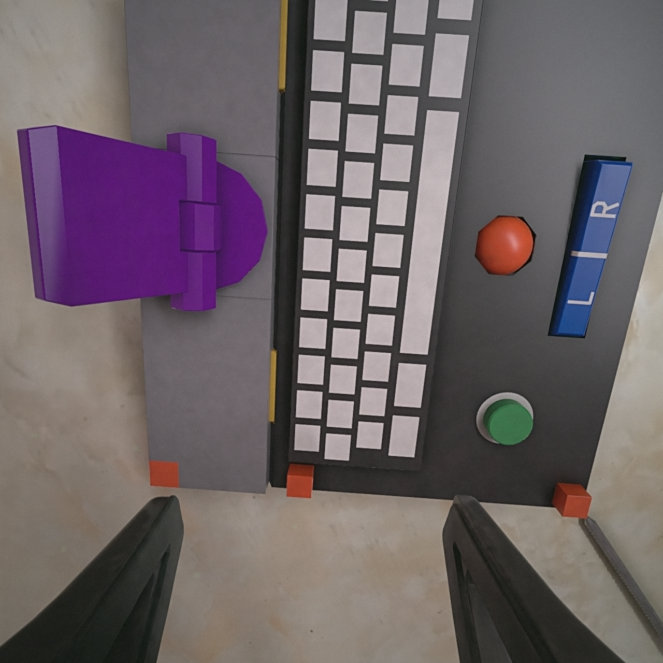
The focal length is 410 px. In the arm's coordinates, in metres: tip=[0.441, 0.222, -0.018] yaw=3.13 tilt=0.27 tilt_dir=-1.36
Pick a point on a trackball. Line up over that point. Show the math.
Trackball: at (506, 251)
Where the gripper would land: (321, 413)
Error right in the picture ≈ 0.060 m
Error up in the picture ≈ 0.064 m
Picture right, in the arm's axes = (cos(yaw), sin(yaw)) = (cos(3.13), sin(3.13)) = (-1.000, 0.012)
Picture up, in the arm's axes = (-sin(yaw), cos(yaw)) = (-0.012, -1.000)
Move = error right × picture right + error up × picture up = 0.060 × (-1.000, 0.012) + 0.064 × (-0.012, -1.000) = (-0.061, -0.063) m
Target = tip + move = (0.441, 0.222) + (-0.061, -0.063) = (0.380, 0.159) m
Distance to move = √((-0.061)² + (-0.063)²) = 0.088 m
Lined up already (within 0.02 m)? 0.088 ≥ 0.02, so no
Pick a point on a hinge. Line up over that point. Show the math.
Hinge: at (205, 222)
Where the gripper would land: (321, 413)
Error right in the picture ≈ -0.038 m
Error up in the picture ≈ 0.069 m
Picture right, in the arm's axes = (cos(yaw), sin(yaw)) = (cos(3.13), sin(3.13)) = (-1.000, 0.012)
Picture up, in the arm's axes = (-sin(yaw), cos(yaw)) = (-0.012, -1.000)
Move = error right × picture right + error up × picture up = -0.038 × (-1.000, 0.012) + 0.069 × (-0.012, -1.000) = (0.037, -0.069) m
Target = tip + move = (0.441, 0.222) + (0.037, -0.069) = (0.478, 0.153) m
Distance to move = √(0.037² + (-0.069)²) = 0.078 m
Lined up already (within 0.02 m)? 0.078 ≥ 0.02, so no
